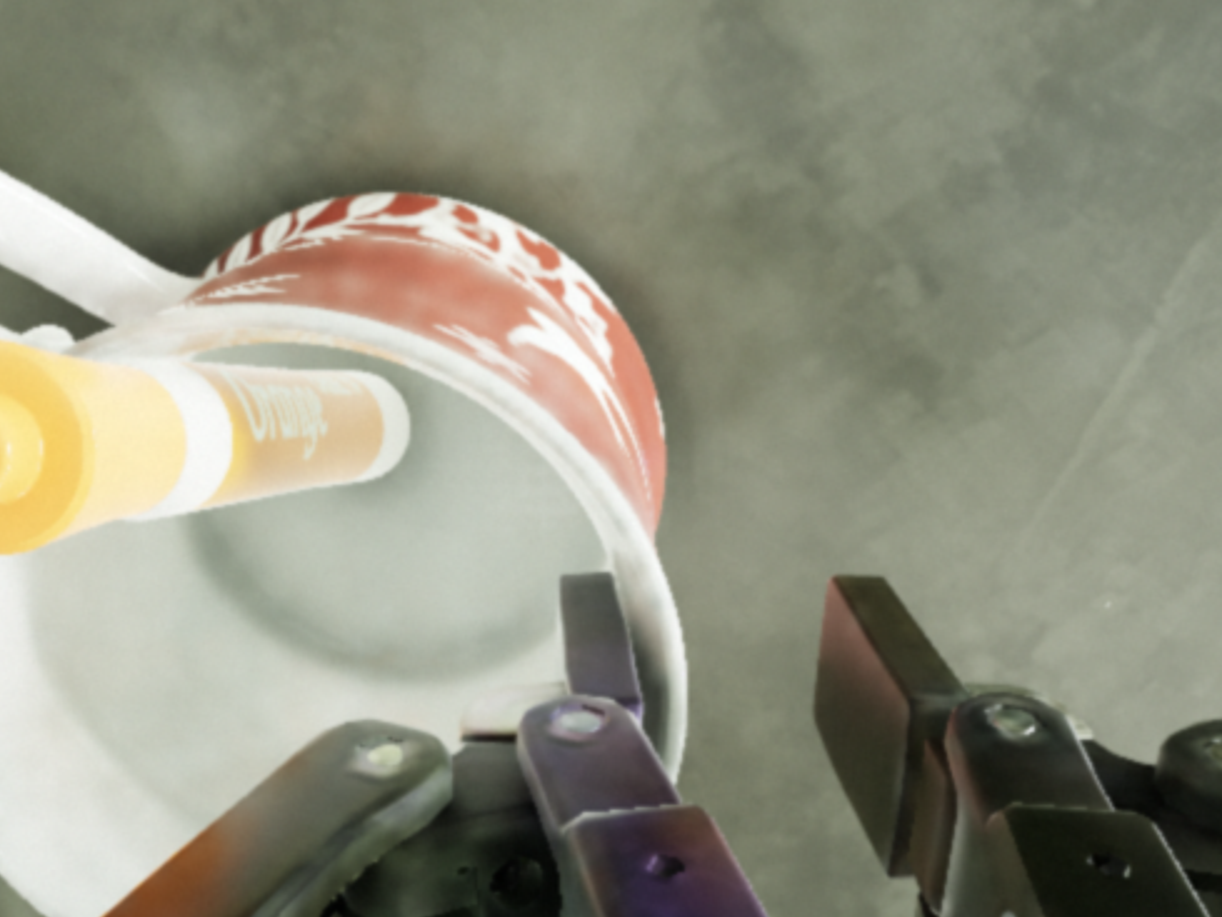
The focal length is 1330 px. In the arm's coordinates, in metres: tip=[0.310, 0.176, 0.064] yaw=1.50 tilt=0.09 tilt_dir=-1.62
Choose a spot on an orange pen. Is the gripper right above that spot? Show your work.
Orange pen: at (358, 421)
Spot straight below the gripper: (688, 477)
Offset right in the picture ≈ -0.052 m
Offset up in the picture ≈ 0.021 m
Picture right, in the arm's axes = (cos(yaw), sin(yaw)) = (cos(1.50), sin(1.50)) = (0.071, 0.997)
Picture up, in the arm's axes = (-sin(yaw), cos(yaw)) = (-0.997, 0.071)
Move = offset right × picture right + offset up × picture up = -0.052 × (0.071, 0.997) + 0.021 × (-0.997, 0.071) = (-0.025, -0.050) m
New position = tip + move = (0.310, 0.176) + (-0.025, -0.050) = (0.285, 0.126) m
Distance to move = √((-0.025)² + (-0.050)²) = 0.056 m
Lined up (within 0.02 m)? 0.056 ≥ 0.02, so no
